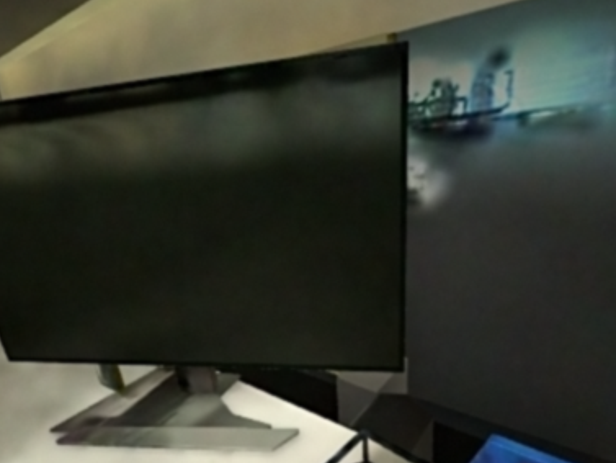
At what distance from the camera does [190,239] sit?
1.563ft

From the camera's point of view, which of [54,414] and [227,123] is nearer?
[227,123]

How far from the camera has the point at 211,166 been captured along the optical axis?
44.6 centimetres

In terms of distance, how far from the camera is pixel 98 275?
50.7 centimetres

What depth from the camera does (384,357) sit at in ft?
1.62

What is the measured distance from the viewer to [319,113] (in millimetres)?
418

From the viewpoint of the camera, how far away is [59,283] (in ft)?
1.70

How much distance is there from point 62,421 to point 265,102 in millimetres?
542

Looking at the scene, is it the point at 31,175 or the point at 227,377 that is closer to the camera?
the point at 31,175

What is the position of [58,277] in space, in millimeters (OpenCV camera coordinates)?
(-352, 64, 516)

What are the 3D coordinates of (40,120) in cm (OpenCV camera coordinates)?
(-32.1, -13.3, 45.2)

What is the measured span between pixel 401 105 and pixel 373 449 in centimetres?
39.5

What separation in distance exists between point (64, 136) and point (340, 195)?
0.34m

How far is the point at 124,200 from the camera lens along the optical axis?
0.47 meters

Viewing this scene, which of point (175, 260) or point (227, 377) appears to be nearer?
point (175, 260)

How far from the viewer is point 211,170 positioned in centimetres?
44.8

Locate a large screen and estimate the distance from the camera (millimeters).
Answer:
[268,244], 467 millimeters

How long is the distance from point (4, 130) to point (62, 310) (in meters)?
0.25
